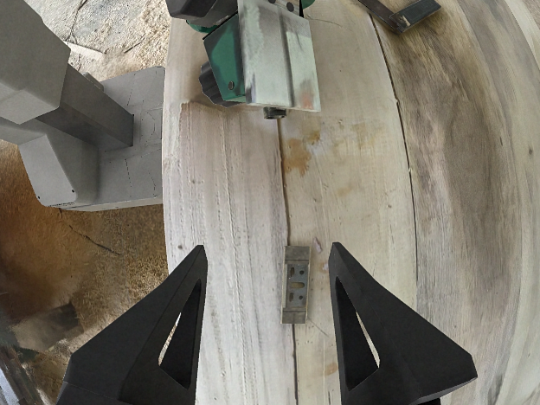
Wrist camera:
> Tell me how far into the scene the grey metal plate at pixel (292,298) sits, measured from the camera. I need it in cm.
The distance between the camera and the grey metal plate at pixel (292,298) comes out to 25.4cm.
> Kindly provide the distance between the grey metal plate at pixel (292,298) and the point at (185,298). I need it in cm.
The 3D distance between the grey metal plate at pixel (292,298) and the point at (185,298) comes to 18.6cm.
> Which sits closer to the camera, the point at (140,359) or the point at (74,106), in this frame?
For the point at (140,359) versus the point at (74,106), closer to the camera is the point at (140,359).
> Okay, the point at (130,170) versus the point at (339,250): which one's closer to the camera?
Of the point at (130,170) and the point at (339,250), nearest the camera position is the point at (339,250).
